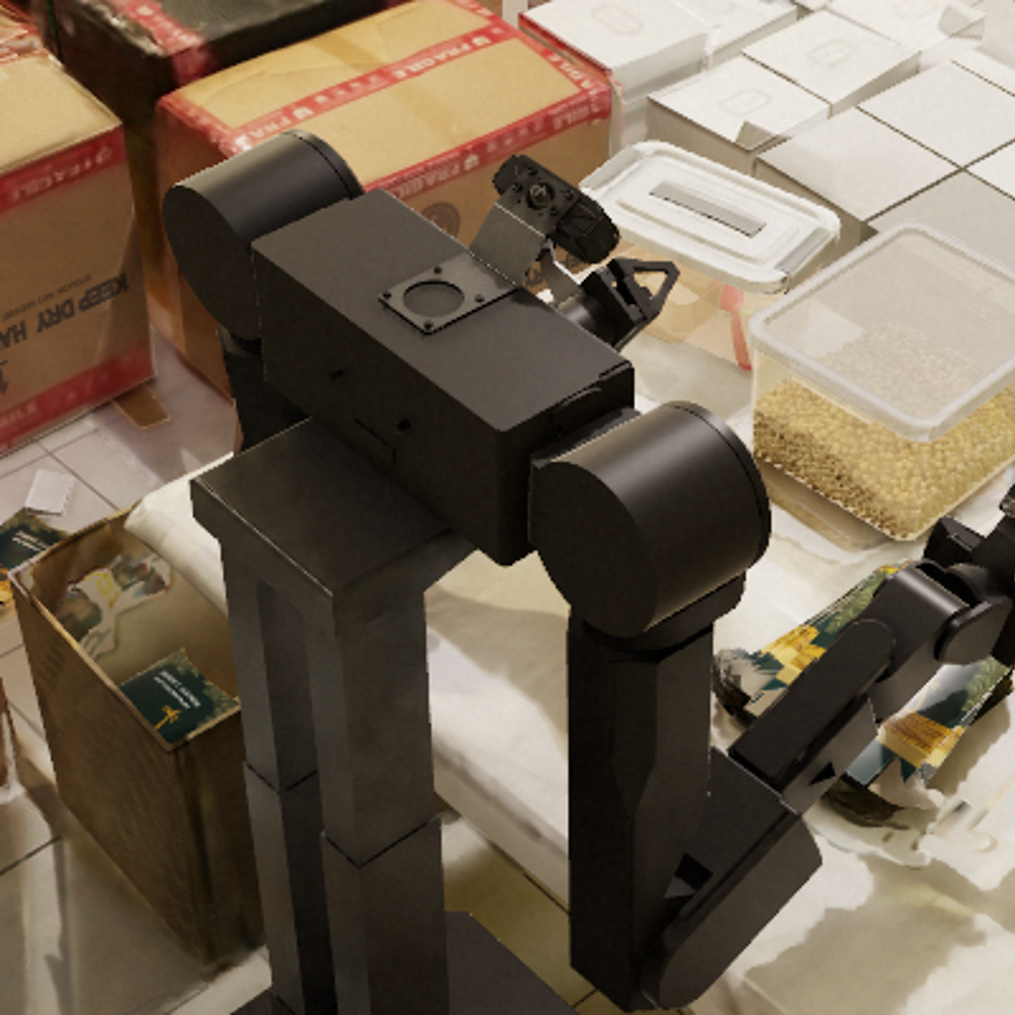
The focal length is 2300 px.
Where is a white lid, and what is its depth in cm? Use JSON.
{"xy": [645, 178], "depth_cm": 234.6}
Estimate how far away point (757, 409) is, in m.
2.189
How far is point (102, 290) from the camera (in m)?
3.243
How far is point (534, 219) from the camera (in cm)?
152.0
